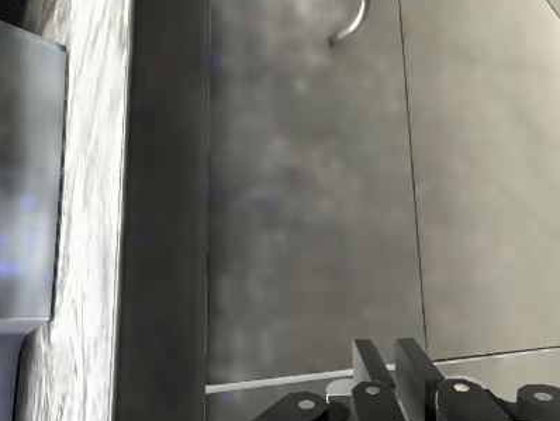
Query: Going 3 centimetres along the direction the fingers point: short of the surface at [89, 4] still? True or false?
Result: true
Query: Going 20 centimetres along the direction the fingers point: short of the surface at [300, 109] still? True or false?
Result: false
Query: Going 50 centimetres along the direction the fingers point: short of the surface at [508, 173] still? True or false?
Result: false
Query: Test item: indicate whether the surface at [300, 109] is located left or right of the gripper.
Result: left
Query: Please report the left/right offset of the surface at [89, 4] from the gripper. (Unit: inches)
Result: left 5.2 inches
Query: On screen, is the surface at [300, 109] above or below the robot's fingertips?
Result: above
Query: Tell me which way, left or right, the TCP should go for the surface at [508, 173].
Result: right
